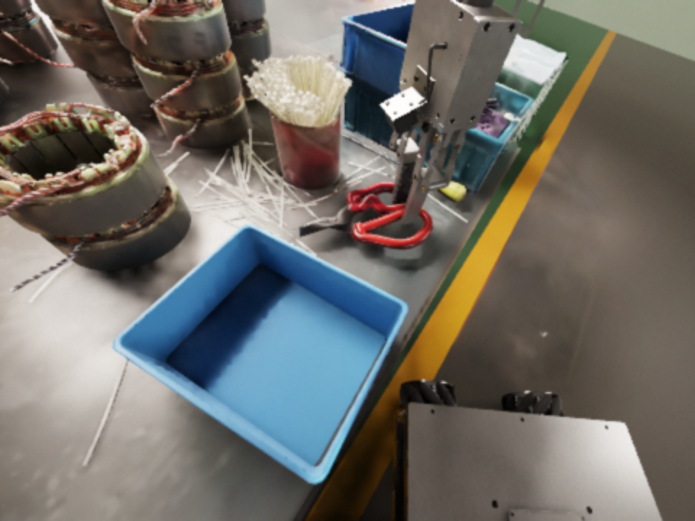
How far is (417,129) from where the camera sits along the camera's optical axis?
0.289 metres

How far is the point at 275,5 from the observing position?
2.813 feet

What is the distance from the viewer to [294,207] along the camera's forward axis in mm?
404

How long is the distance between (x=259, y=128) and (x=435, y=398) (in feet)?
2.626

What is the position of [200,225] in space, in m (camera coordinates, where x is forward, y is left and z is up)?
(0.382, 0.174, 0.044)

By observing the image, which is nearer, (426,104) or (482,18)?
(482,18)

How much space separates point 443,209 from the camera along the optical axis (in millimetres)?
426

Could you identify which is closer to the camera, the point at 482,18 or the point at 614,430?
the point at 482,18

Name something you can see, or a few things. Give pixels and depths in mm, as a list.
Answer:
- red cup [309,165]: 393 mm
- blue bin [252,372]: 282 mm
- copper wound stator [32,142]: 295 mm

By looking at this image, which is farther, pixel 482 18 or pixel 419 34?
pixel 419 34

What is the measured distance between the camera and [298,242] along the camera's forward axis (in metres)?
0.371

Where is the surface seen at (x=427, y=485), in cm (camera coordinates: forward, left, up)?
(59.7, -17.8, -47.8)

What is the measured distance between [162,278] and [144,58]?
10.22 inches

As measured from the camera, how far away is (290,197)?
1.375ft

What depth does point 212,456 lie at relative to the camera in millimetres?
247

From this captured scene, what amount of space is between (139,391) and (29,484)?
7.7 cm

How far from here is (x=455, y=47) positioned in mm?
202

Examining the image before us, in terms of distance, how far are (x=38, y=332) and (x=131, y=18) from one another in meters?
0.322
